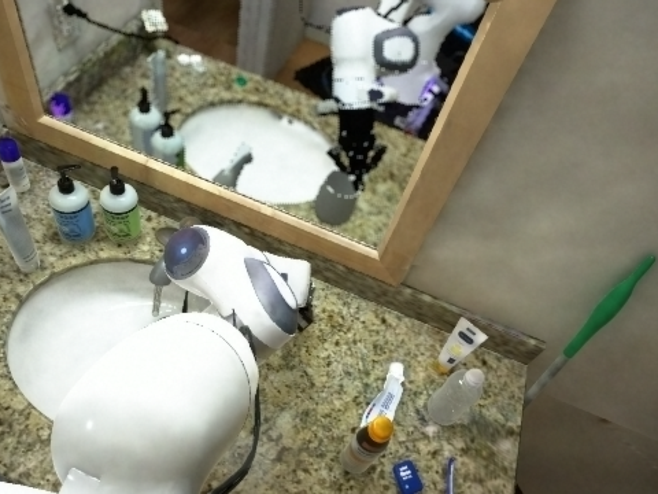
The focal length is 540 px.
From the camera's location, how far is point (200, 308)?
817mm

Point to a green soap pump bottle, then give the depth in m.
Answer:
[119, 228], 1.040 m

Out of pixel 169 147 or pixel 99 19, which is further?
pixel 169 147

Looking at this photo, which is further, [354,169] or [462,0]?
[354,169]

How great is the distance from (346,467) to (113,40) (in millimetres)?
797

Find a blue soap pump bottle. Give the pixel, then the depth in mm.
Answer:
(69, 227), 1015 mm

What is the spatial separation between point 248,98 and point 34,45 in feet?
1.33

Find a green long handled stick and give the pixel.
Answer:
[606,314]

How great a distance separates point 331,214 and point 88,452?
735 mm

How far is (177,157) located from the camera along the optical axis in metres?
1.02

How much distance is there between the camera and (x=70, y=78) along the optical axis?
3.165ft

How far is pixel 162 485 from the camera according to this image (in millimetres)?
299

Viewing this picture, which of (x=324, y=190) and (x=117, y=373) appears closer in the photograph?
(x=117, y=373)

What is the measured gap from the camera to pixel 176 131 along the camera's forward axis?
97.1cm

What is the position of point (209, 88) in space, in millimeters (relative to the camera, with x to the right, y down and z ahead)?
(-195, -258, 875)

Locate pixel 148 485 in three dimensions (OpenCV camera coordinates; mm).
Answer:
(-99, 131, 296)

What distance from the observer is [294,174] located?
0.95 metres

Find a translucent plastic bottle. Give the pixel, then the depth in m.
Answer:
(462, 400), 0.896 m

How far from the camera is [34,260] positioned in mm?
994

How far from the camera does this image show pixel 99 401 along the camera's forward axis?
0.30 metres

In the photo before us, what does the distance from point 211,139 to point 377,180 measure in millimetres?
307
